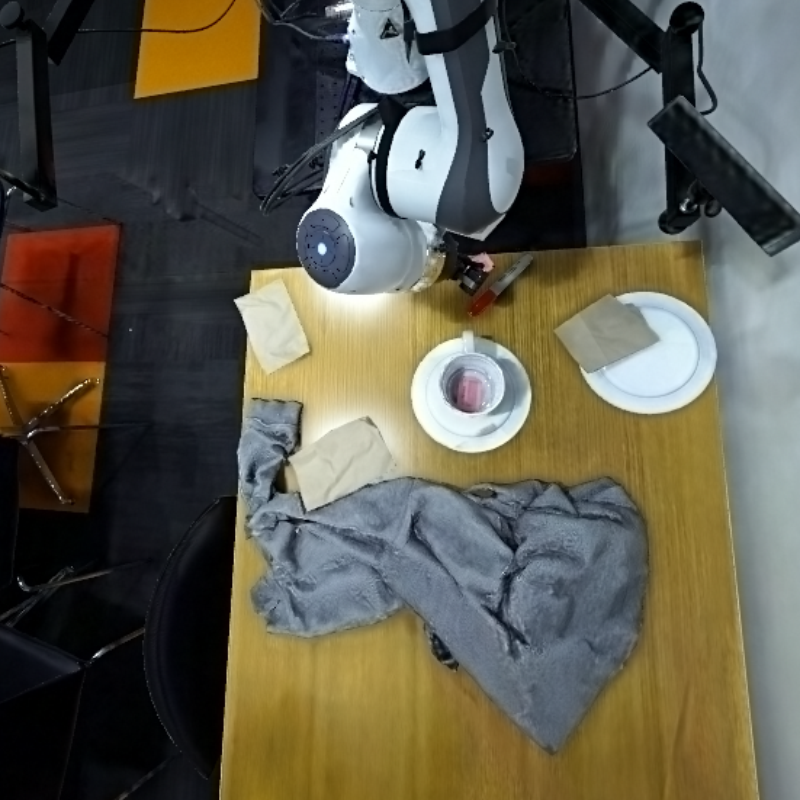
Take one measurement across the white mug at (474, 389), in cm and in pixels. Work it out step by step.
True size ≈ 8.9 cm
Edge pixels: (451, 358), (491, 410)
Apparent size = √((491 − 451)² + (410 − 358)²) = 66 px
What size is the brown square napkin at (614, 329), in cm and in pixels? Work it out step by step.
True size ≈ 11.8 cm
Edge pixels: (572, 356), (641, 313)
Apparent size = √((641 − 572)² + (356 − 313)²) = 81 px
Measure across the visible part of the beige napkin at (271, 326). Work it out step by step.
True size ≈ 10.1 cm
Edge pixels: (249, 336), (297, 316)
Apparent size = √((297 − 249)² + (336 − 316)²) = 52 px
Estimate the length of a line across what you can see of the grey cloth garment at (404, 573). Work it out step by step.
True size ≈ 59.1 cm
Edge pixels: (245, 535), (640, 630)
Apparent size = √((640 − 245)² + (630 − 535)²) = 406 px
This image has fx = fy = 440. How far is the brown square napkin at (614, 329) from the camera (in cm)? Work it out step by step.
Depth = focal length × true size ÷ apparent size = 440 × 11.8 ÷ 81 = 64.1 cm
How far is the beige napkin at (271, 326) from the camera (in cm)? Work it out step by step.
Depth = focal length × true size ÷ apparent size = 440 × 10.1 ÷ 52 = 85.5 cm
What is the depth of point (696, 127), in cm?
40.7
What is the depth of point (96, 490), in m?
1.755
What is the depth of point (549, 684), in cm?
57.7
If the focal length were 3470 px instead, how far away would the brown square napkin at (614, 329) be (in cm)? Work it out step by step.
Depth = focal length × true size ÷ apparent size = 3470 × 11.8 ÷ 81 = 505.5 cm
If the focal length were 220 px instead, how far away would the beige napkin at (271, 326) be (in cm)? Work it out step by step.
Depth = focal length × true size ÷ apparent size = 220 × 10.1 ÷ 52 = 42.7 cm
